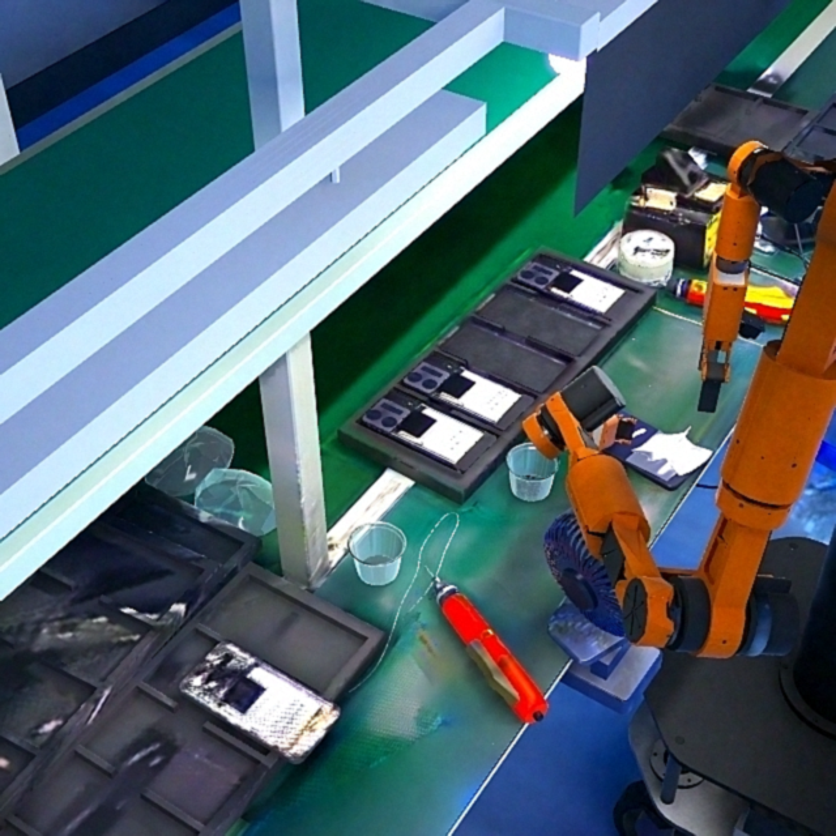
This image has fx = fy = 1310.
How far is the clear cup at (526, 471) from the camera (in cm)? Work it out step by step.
Real size ≈ 6.1 cm
Opposite edges: (505, 463), (552, 481)
Size in pixels = sqrt((552 - 505)^2 + (481 - 463)^2) = 50 px
Distance from the camera = focal length * real size / size in pixels = 1310 * 6.1 / 50 = 159.8 cm
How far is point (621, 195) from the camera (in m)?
2.119
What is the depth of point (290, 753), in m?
1.302
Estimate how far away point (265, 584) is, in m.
1.479
